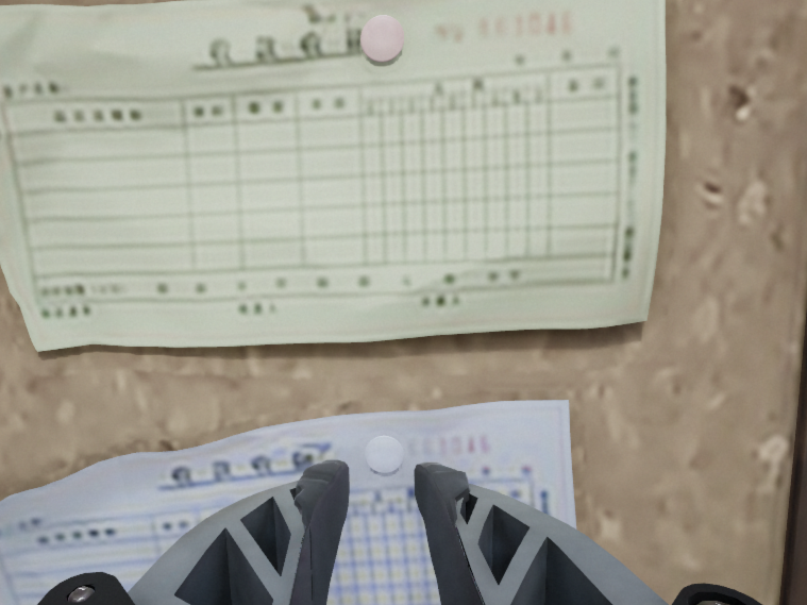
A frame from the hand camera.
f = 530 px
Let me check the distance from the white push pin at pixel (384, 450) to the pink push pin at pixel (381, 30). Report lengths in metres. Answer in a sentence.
My estimate is 0.106 m.

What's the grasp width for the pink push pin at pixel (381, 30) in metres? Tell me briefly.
0.010 m or so.

